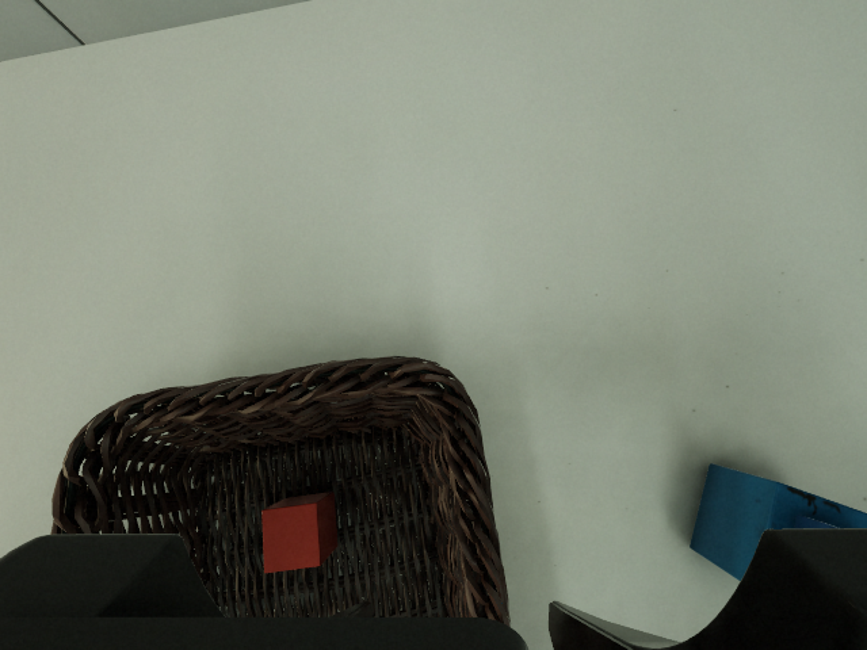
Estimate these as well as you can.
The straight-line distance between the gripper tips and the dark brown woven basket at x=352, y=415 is 11 centimetres.
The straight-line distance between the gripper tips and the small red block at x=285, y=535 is 10 centimetres.
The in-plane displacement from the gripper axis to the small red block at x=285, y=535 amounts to 8 centimetres to the left and 2 centimetres down.
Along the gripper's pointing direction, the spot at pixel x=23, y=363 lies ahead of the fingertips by 13 centimetres.
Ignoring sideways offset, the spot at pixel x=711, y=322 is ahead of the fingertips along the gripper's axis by 14 centimetres.
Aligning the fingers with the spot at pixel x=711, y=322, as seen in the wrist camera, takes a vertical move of 7 centimetres up.
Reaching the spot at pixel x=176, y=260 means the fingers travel 19 centimetres to the left, 11 centimetres up and 16 centimetres forward.
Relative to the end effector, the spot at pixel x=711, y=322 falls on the right.
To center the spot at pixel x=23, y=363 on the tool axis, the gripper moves 29 centimetres to the left and 4 centimetres up.
